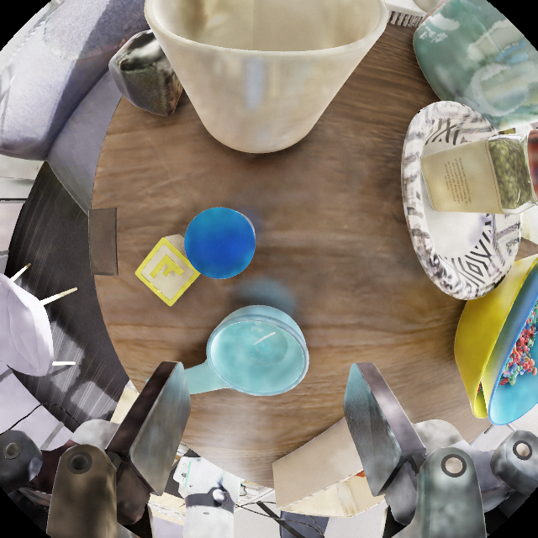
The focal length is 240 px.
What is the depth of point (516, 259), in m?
0.175
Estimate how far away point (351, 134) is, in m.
0.142
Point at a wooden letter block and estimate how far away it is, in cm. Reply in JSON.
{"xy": [158, 271], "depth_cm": 12.2}
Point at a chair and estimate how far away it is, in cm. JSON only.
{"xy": [19, 319], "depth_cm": 83.6}
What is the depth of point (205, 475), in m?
0.399
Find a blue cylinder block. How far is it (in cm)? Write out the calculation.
Location: (221, 237)
Opposite edges: (184, 242), (255, 242)
Size in the image = 255 - 184 = 71 px
True size ~ 2.9 cm
Depth = focal length * true size / size in the image = 240 * 2.9 / 71 = 9.8 cm
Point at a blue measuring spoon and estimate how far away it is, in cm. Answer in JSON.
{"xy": [259, 333], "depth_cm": 16.4}
